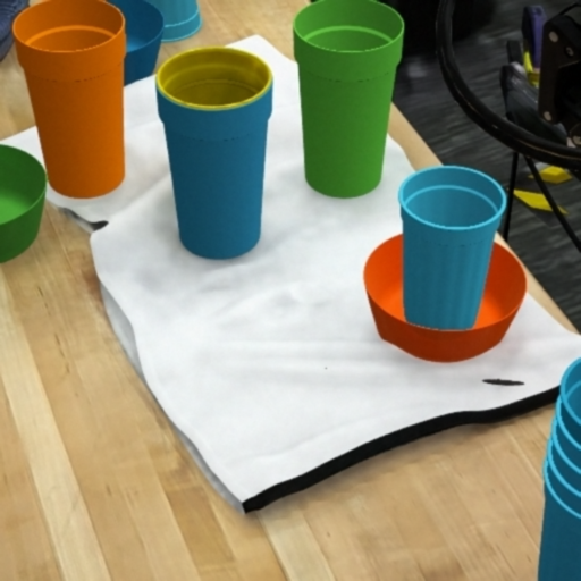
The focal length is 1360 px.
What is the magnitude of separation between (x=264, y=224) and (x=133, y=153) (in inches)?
5.91

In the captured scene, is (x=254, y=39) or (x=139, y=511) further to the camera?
(x=254, y=39)

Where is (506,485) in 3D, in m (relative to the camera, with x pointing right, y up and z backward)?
(0.145, -0.130, -0.909)

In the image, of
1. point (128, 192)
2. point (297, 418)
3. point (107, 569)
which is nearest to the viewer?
point (107, 569)

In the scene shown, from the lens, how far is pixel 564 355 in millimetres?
989

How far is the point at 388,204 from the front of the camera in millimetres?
1143

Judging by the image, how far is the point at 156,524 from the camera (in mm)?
881

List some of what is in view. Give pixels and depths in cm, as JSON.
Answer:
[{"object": "green cup", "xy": [344, 72], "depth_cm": 105.6}, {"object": "light blue cup", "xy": [432, 241], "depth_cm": 93.5}, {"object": "orange cup", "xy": [87, 143], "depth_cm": 110.8}]

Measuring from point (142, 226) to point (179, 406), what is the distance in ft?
0.64

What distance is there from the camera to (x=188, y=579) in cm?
84.8

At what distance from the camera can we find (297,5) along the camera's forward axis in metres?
1.41

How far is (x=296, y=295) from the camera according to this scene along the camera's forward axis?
1043 mm

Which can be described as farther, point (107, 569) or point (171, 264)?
point (171, 264)

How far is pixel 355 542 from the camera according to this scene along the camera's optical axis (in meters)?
0.87

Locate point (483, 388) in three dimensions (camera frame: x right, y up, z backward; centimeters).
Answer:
(13.9, -7.0, -97.3)

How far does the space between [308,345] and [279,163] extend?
237mm

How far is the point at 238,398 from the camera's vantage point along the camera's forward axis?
966 millimetres

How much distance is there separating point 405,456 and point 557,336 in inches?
6.36
